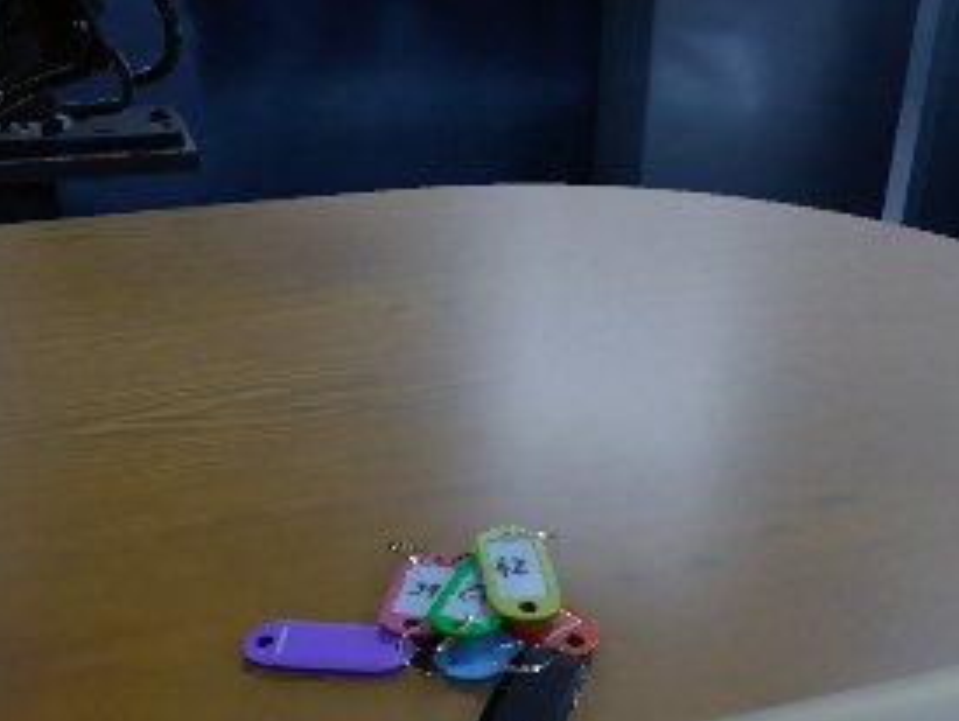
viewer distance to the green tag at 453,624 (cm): 38
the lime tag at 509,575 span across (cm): 2
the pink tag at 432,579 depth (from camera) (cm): 41
